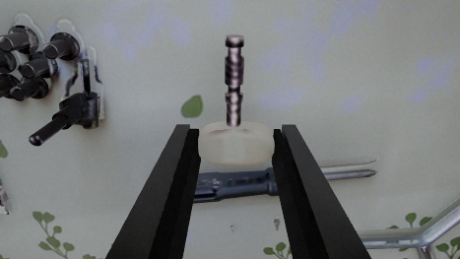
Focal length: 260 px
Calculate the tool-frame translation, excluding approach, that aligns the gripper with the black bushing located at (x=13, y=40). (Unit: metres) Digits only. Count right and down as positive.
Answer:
-0.104, -0.023
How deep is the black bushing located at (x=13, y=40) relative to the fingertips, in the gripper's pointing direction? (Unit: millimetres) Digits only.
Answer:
52
